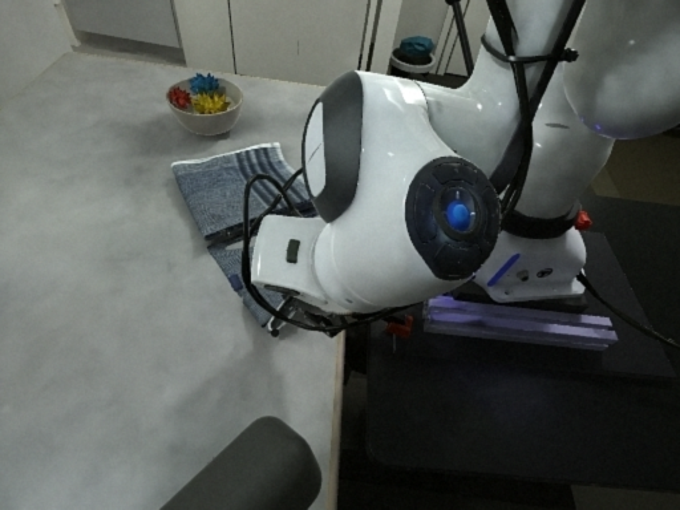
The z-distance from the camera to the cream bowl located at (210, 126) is 77.0 centimetres.
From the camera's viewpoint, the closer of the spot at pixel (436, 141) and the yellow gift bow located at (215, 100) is the spot at pixel (436, 141).
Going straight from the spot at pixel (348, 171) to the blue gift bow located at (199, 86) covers 69.5 centimetres.
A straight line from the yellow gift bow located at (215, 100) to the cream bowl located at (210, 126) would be 5.3 centimetres long.
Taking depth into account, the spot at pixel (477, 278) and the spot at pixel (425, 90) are 37.3 centimetres apart.
